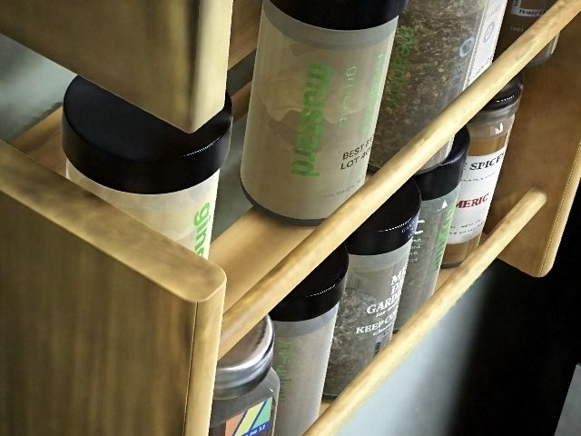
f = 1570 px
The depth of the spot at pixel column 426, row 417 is 43.7 inches.
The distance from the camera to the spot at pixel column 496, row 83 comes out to 23.2 inches.
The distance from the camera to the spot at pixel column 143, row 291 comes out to 17.1 inches.
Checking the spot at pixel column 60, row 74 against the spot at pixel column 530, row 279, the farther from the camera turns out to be the spot at pixel column 530, row 279.
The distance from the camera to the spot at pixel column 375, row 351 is 26.6 inches.
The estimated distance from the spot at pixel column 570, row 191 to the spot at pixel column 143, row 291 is 13.9 inches.
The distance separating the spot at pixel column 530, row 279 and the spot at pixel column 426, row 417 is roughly 5.9 inches.
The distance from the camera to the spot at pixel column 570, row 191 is 29.2 inches.
